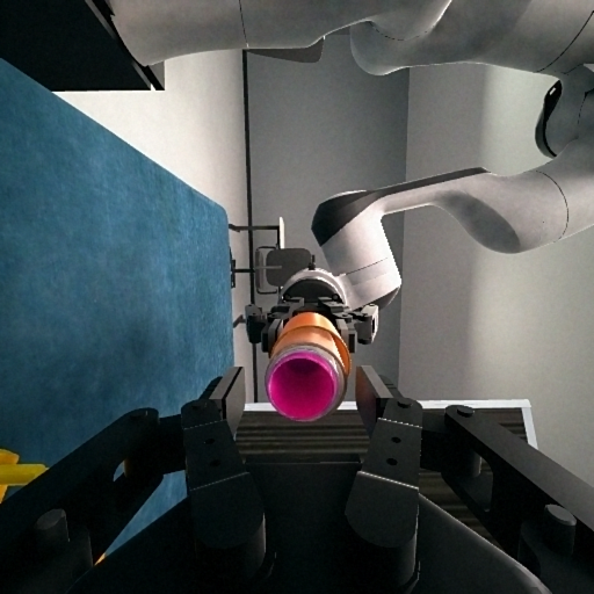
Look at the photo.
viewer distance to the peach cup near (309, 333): 0.159 m
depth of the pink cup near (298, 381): 0.178 m
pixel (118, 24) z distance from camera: 0.326 m
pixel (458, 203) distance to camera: 0.412 m
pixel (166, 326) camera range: 0.459 m
